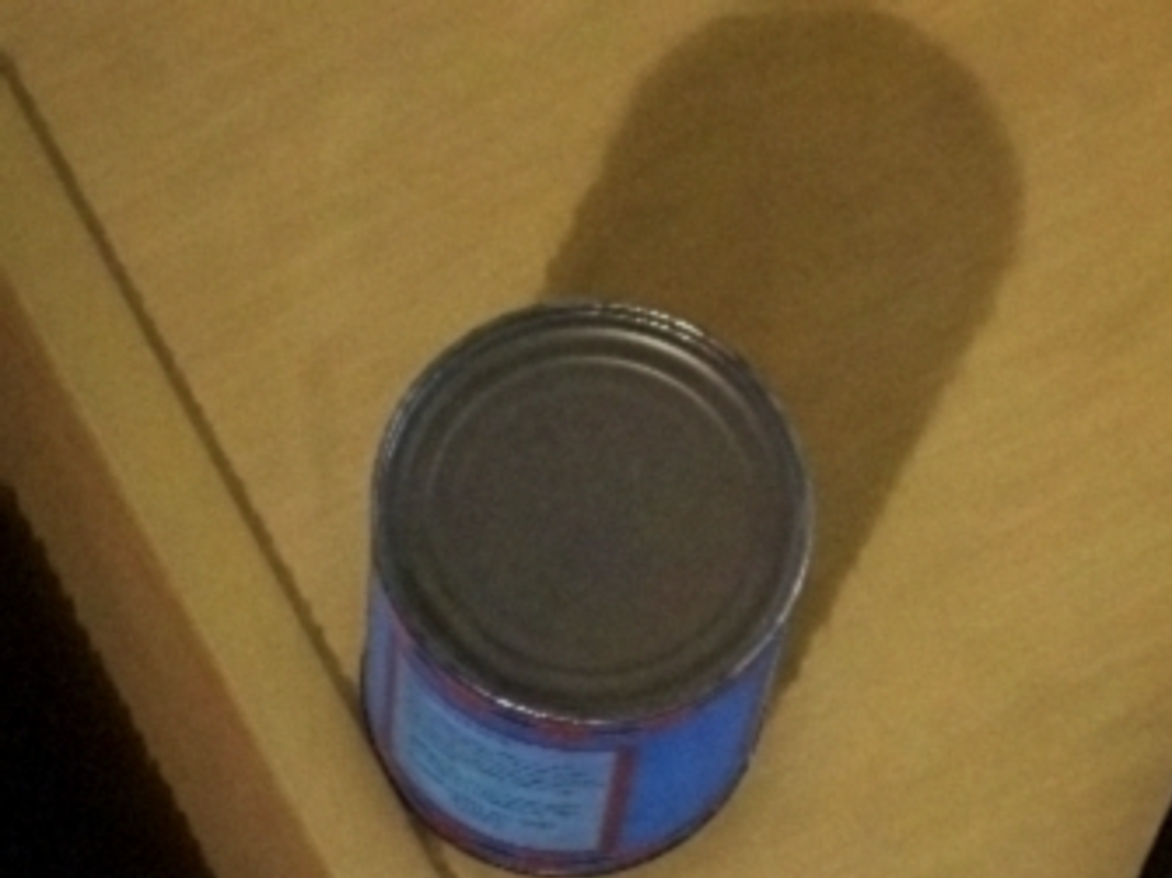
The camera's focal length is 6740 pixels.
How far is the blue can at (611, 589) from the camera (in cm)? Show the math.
True size ≈ 7.2 cm
Edges: (367, 576), (793, 600)
Size in the image = √((793 − 367)² + (600 − 576)²) = 427 px
Depth = focal length × true size ÷ size in the image = 6740 × 7.2 ÷ 427 = 113.6 cm
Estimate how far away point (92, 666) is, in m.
1.45
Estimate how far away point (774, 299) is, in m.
1.27
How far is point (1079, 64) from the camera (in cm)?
129.1
